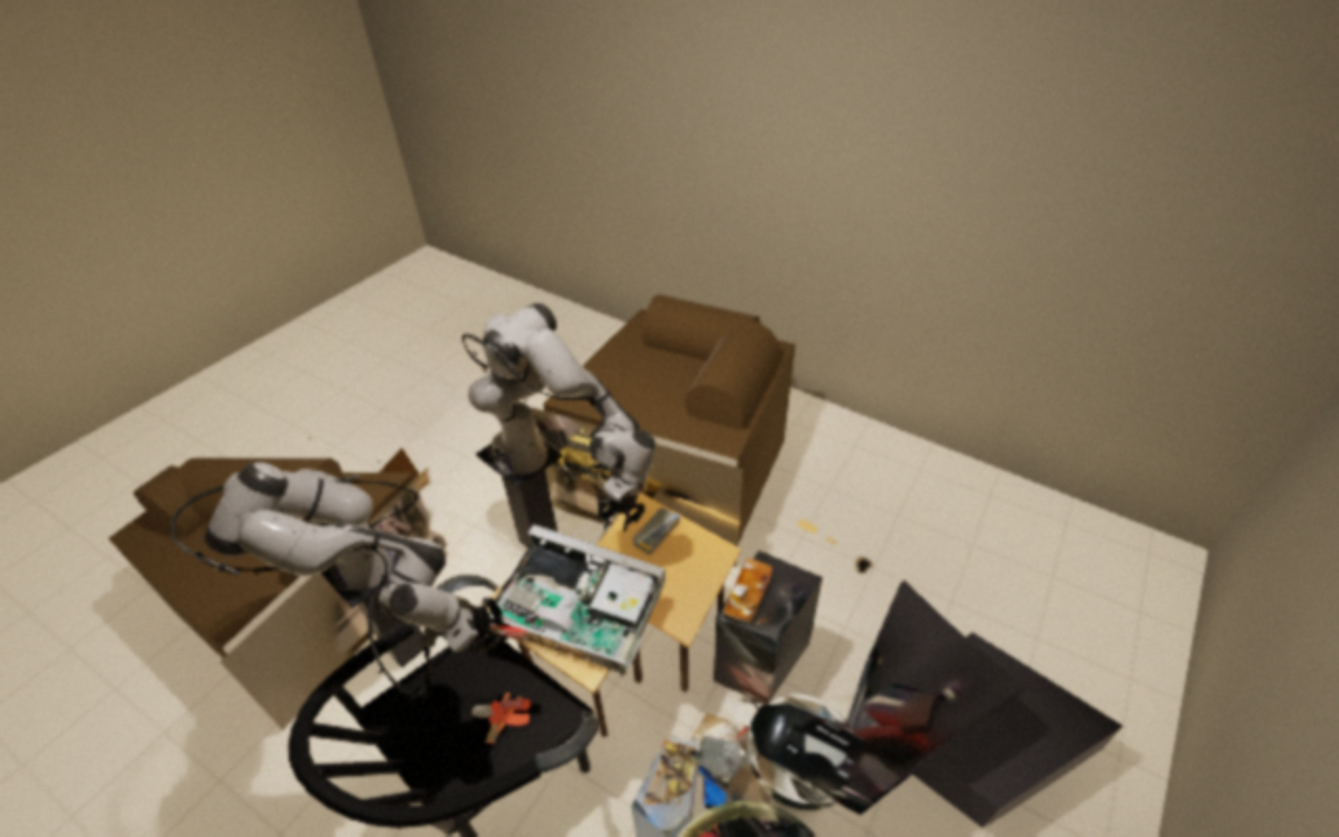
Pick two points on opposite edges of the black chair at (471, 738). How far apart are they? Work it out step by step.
True size ≈ 68.4 cm
Opposite edges: (288, 738), (593, 738)
Size in pixels = 593 − 288 = 305 px
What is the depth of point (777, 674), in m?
2.24
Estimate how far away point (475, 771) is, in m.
1.85
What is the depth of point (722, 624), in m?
2.14
